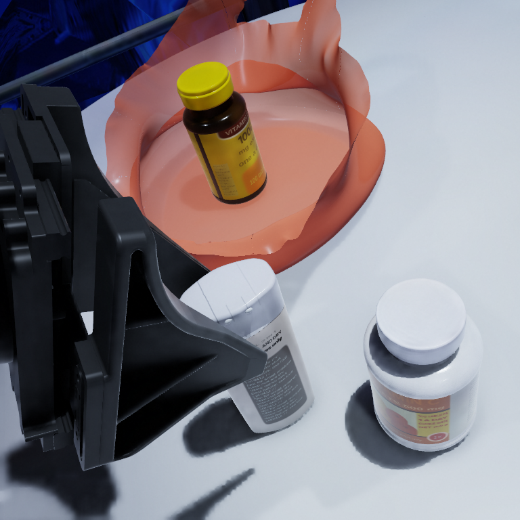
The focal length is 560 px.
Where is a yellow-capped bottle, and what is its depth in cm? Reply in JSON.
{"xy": [219, 137], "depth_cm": 41.3}
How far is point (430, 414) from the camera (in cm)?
26.6
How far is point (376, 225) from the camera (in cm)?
41.8
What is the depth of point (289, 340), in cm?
28.3
